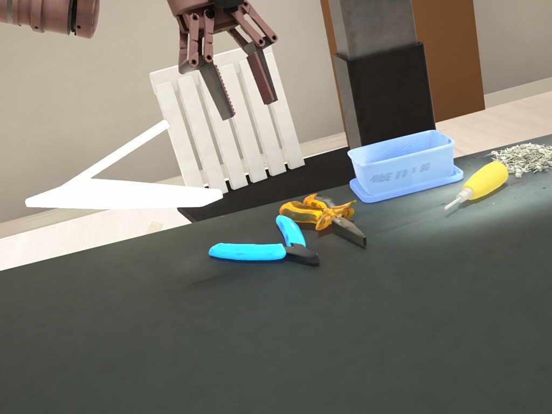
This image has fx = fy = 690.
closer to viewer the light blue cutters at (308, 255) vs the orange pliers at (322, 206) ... The light blue cutters
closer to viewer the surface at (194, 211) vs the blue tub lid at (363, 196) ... The blue tub lid at (363, 196)
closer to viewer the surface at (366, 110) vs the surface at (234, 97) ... The surface at (366, 110)
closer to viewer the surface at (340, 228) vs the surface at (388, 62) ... The surface at (340, 228)
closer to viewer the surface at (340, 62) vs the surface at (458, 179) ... The surface at (458, 179)
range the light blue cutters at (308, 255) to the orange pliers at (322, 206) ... 5 inches
